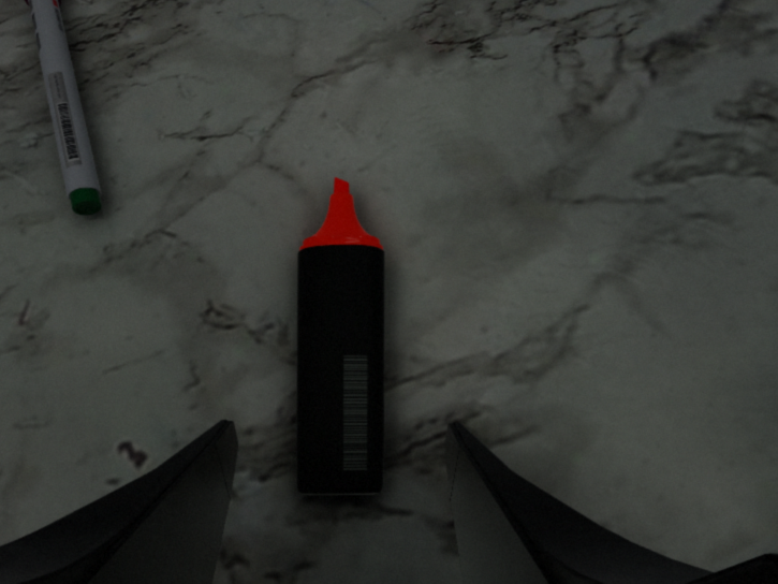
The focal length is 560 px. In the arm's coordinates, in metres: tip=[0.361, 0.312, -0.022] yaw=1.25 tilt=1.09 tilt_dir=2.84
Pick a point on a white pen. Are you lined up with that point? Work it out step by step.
White pen: pixel (59, 60)
Where the gripper would land if lowered straight down: (344, 420)
Error right in the image ~ -0.105 m
Error up in the image ~ 0.128 m
Image right, in the arm's axes = (cos(yaw), sin(yaw)) = (cos(1.25), sin(1.25)) = (0.315, 0.949)
Image up, in the arm's axes = (-sin(yaw), cos(yaw)) = (-0.949, 0.315)
Move = error right * image right + error up * image up = -0.105 * (0.315, 0.949) + 0.128 * (-0.949, 0.315) = (-0.155, -0.059) m
Target = tip + move = (0.361, 0.312) + (-0.155, -0.059) = (0.206, 0.253) m
Distance to move = sqrt((-0.155)**2 + (-0.059)**2) = 0.166 m
Lined up (within 0.02 m)? 0.166 >= 0.02, so no
